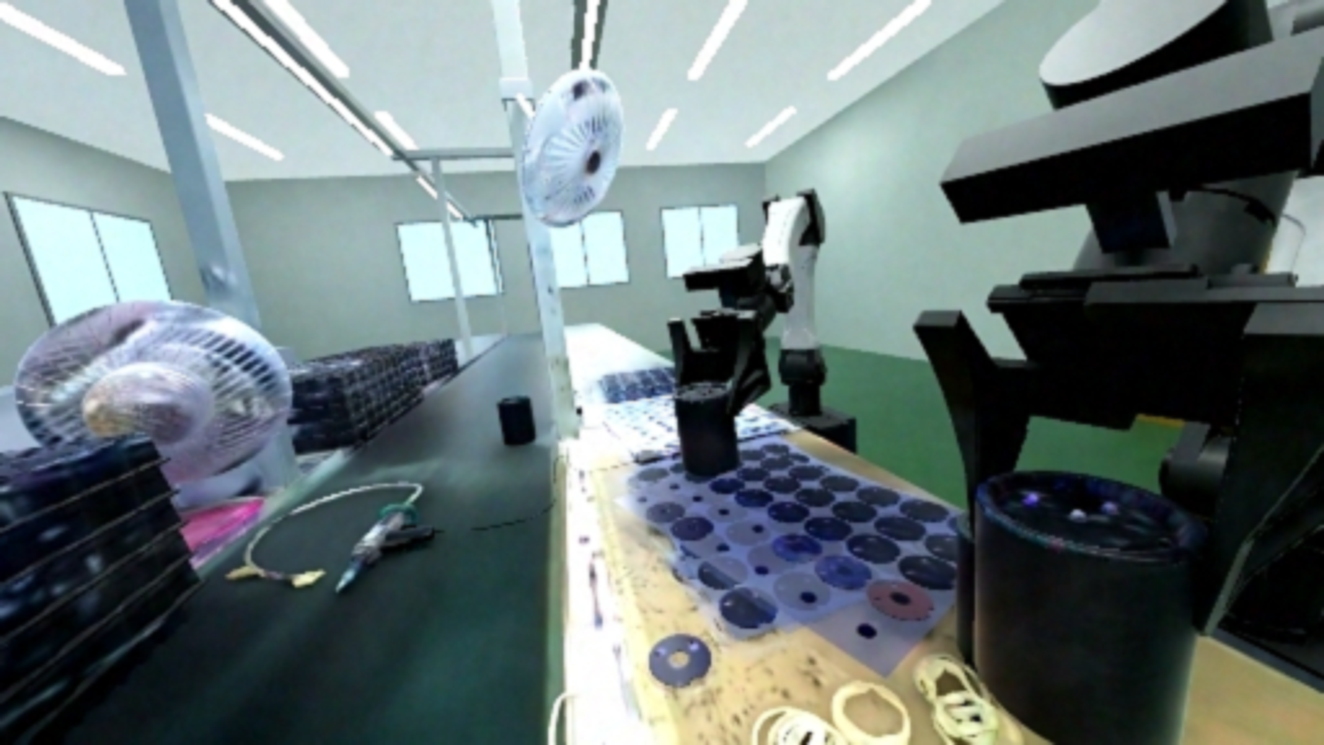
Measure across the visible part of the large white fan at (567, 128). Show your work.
True span ≈ 16.7 cm
Opposite edges: (556, 80), (587, 214)
Span in pixels = √((587 − 556)² + (214 − 80)²) = 138 px
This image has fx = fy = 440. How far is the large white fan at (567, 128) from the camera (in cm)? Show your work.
Distance from the camera = focal length × true span ÷ span in pixels = 440 × 16.7 ÷ 138 = 53.2 cm
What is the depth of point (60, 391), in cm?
52.6
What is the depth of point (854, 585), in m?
0.377
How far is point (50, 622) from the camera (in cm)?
35.4
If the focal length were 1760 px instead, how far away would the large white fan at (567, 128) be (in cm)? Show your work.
Distance from the camera = focal length × true span ÷ span in pixels = 1760 × 16.7 ÷ 138 = 213.0 cm
